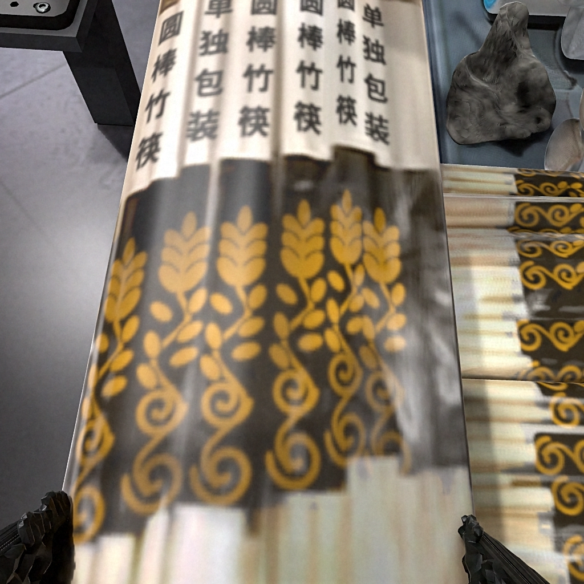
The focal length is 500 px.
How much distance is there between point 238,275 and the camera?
0.096 meters

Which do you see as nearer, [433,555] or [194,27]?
[433,555]

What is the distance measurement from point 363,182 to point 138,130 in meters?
0.055

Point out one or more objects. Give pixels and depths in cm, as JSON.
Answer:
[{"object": "grey cloth", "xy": [510, 74], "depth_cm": 31.2}]

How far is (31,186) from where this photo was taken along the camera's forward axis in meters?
0.492

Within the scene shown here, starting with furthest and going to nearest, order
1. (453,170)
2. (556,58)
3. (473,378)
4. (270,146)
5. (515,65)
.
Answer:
(556,58) > (515,65) > (453,170) > (473,378) > (270,146)

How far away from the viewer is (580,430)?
0.148m

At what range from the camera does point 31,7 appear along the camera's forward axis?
0.328 meters

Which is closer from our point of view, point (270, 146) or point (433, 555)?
point (433, 555)

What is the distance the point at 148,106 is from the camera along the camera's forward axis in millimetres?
121

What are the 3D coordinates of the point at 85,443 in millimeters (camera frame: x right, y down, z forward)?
(-36, 27, 87)

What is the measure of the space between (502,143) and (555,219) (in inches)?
5.84

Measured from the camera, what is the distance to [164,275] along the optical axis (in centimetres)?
9.8

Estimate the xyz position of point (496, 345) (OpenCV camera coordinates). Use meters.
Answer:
(0.065, 0.017, 0.160)

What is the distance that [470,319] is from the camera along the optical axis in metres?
0.163

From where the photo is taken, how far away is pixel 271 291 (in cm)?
9.5

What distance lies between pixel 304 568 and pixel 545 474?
0.100 m

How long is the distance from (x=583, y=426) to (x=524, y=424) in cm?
1.7
